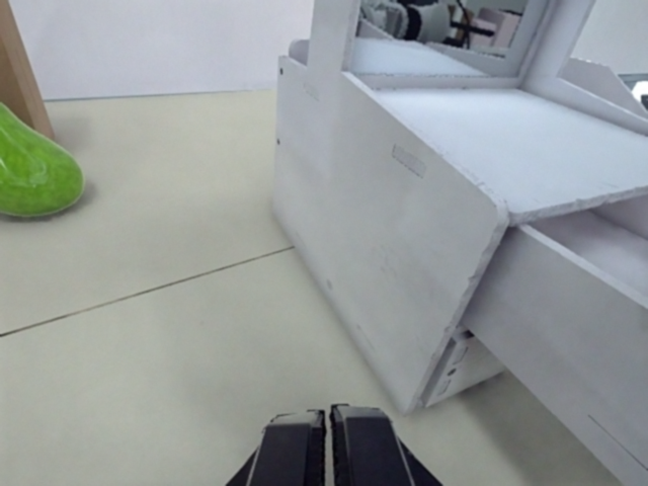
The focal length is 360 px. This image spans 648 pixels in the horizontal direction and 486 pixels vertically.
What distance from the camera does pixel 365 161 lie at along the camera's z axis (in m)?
0.165

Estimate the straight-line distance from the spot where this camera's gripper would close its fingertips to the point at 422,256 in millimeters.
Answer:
80

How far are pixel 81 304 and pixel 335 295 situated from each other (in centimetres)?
14.8

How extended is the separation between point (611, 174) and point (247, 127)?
1.304ft

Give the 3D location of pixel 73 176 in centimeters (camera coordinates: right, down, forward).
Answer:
(-18.7, -5.0, 26.9)

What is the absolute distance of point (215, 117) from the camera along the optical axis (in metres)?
0.471

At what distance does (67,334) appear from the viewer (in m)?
0.192

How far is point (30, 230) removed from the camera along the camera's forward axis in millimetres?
255

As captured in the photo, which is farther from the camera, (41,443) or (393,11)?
(393,11)

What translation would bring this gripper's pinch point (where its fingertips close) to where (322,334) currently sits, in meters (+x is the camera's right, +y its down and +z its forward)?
(-0.002, 0.014, 0.133)

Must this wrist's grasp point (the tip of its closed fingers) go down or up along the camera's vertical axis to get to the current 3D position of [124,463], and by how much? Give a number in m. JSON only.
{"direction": "down", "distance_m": 0.051}

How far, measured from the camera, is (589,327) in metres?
0.101

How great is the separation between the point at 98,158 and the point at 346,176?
287 mm

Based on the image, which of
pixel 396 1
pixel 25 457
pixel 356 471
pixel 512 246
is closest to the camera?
pixel 356 471

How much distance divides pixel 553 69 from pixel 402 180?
0.174 m

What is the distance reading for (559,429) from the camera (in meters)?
0.181

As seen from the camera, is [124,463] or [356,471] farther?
[124,463]

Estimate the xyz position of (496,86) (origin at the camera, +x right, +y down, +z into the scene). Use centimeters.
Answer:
(11.8, -10.7, 24.7)

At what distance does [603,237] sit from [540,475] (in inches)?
4.93

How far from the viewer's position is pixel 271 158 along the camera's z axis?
15.49 inches

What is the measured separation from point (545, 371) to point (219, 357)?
5.87 inches

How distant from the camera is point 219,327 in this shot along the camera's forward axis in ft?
0.679

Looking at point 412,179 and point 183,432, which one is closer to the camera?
point 412,179

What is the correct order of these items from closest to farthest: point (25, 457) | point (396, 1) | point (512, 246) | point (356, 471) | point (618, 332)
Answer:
point (356, 471)
point (618, 332)
point (512, 246)
point (25, 457)
point (396, 1)

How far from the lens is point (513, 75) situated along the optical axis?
9.80 inches

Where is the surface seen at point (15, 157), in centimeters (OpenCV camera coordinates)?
(-20.7, -5.7, 24.2)

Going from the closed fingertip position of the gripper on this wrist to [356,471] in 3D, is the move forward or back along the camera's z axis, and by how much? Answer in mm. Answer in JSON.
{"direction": "back", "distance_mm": 39}
